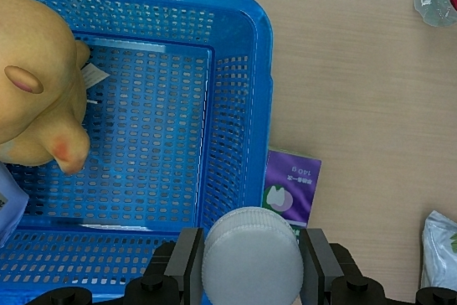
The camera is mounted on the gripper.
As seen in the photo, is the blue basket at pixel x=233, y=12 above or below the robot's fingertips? above
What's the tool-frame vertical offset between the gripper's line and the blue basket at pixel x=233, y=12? up by 10.4cm
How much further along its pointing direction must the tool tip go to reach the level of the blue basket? 25.5cm
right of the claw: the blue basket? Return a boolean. false
